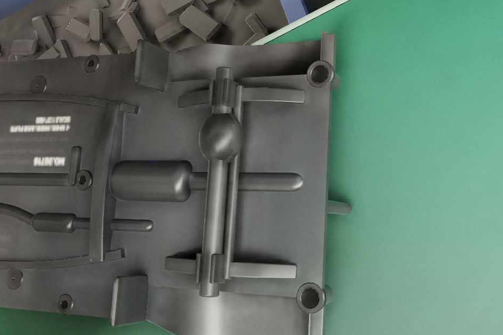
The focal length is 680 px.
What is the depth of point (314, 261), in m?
0.152
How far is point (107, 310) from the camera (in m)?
0.169
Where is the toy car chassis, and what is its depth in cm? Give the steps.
Position in the image: (130, 192)
Opposite edges: (173, 51), (173, 334)
Span in the image = 334 - 51 = 283 px
Real span: about 7.2 cm
Depth = focal length * real span / span in the image = 680 * 7.2 / 283 = 17.3 cm
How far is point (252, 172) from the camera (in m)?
0.162
